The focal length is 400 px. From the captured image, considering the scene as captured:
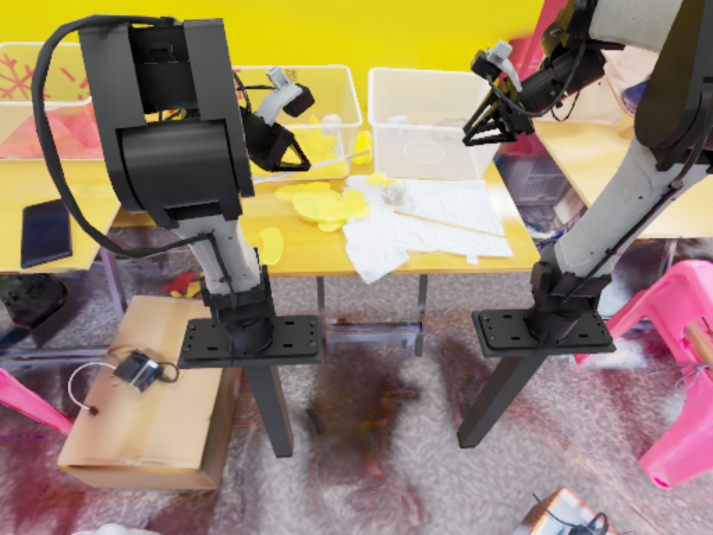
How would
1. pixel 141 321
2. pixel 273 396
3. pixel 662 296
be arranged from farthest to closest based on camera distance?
1. pixel 141 321
2. pixel 662 296
3. pixel 273 396

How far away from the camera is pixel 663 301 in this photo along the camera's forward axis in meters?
0.924

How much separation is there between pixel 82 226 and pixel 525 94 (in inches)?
23.34

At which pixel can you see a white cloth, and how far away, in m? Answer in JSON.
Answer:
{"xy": [389, 234], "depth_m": 0.805}

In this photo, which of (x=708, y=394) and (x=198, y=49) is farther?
(x=708, y=394)

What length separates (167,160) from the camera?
27.0cm

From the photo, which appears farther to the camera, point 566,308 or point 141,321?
point 141,321

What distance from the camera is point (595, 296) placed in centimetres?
56.6

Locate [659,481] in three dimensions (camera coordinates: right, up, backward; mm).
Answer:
(734, -518, -975)

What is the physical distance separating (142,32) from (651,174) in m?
0.451

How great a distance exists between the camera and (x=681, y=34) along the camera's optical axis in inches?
13.19

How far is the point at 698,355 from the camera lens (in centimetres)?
87.4

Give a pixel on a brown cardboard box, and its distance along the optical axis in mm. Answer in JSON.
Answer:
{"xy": [173, 443], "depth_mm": 834}

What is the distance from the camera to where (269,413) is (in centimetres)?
77.8

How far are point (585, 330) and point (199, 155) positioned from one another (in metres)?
0.620

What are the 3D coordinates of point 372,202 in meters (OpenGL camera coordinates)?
(0.035, 0.140, -0.872)

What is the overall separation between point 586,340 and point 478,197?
0.394 m

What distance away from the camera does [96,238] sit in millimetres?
247

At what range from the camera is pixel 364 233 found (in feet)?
2.638

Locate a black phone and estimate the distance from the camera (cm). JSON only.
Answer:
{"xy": [50, 233], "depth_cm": 70.2}
